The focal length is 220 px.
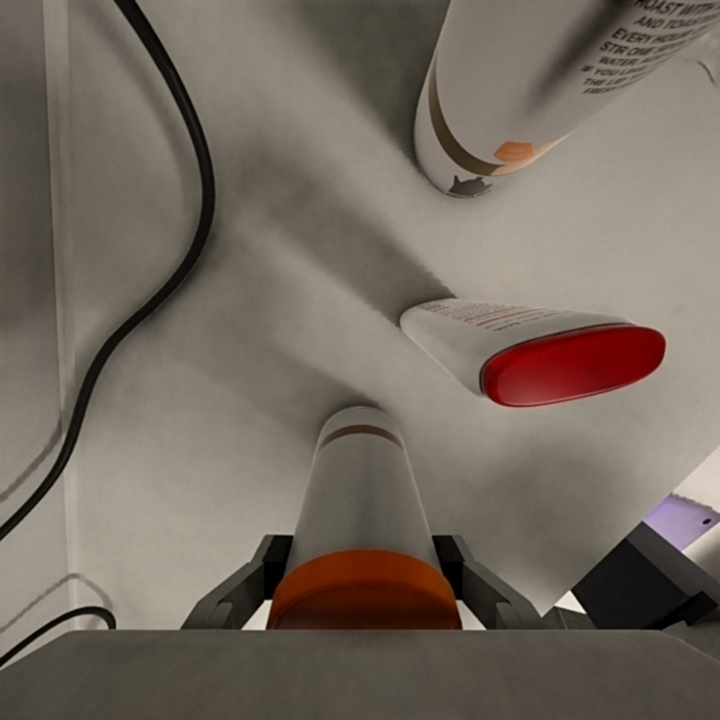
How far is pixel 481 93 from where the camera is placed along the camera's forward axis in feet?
0.259

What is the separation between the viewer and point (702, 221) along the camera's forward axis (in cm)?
15.1

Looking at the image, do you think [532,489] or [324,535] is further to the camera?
[532,489]

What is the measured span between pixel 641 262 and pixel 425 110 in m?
0.187

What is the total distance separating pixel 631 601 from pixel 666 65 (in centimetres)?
60.6

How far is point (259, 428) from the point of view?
0.198 metres

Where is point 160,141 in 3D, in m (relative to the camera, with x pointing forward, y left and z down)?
(0.135, 0.123, -0.135)

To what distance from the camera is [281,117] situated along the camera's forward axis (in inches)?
5.19

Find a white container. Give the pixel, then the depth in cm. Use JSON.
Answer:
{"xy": [553, 344], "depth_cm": 5.5}

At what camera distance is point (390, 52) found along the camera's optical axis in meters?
0.124

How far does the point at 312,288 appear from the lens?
162 mm

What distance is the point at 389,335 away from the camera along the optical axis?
17.3cm

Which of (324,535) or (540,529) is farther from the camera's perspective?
(540,529)

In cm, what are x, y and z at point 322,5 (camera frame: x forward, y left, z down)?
(11.8, 2.0, -19.1)

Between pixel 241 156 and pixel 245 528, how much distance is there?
1.079ft

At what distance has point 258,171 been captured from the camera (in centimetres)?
14.0

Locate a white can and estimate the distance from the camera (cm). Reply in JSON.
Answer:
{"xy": [373, 478], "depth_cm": 11.3}

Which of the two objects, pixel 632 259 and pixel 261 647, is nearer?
pixel 261 647

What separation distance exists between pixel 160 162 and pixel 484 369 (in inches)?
8.60
